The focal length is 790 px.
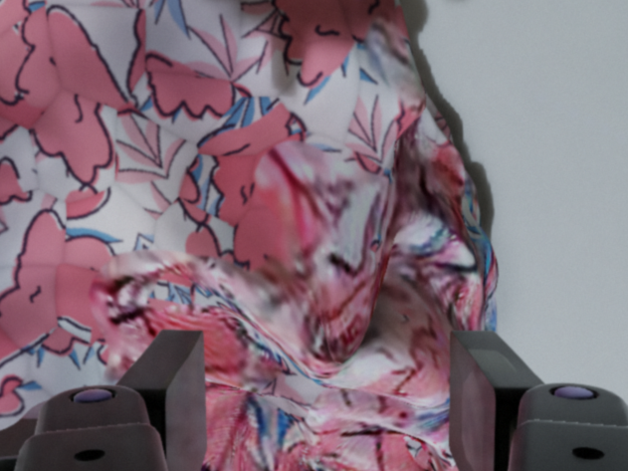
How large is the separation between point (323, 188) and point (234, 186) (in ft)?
0.091

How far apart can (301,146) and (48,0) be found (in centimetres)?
8.8

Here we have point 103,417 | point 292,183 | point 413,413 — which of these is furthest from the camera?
point 413,413

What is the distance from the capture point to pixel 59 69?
9.39 inches

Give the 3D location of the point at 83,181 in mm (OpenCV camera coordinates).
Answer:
(-71, -16, 243)

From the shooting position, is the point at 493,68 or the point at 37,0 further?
the point at 493,68

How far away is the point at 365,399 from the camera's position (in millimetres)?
242

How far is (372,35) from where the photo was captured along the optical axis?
23.2 cm

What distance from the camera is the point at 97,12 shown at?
0.776 feet

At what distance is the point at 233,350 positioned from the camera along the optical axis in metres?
0.247

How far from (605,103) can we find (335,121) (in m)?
0.123

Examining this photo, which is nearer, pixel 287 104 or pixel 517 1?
pixel 287 104

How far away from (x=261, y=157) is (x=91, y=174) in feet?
0.179

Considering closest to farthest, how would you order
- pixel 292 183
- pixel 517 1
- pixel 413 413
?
pixel 292 183, pixel 413 413, pixel 517 1

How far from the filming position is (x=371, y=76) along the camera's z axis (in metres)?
0.229

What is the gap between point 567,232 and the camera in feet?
0.997

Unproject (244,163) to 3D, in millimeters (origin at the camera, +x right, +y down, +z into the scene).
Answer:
(-20, -21, 233)

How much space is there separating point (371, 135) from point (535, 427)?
17.0 centimetres

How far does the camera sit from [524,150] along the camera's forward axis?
0.983 feet

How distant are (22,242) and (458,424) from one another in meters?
0.167

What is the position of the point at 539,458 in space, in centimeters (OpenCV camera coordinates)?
(1.8, 1.7, 6.2)

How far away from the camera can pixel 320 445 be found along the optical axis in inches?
9.99

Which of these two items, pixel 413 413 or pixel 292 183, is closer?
pixel 292 183
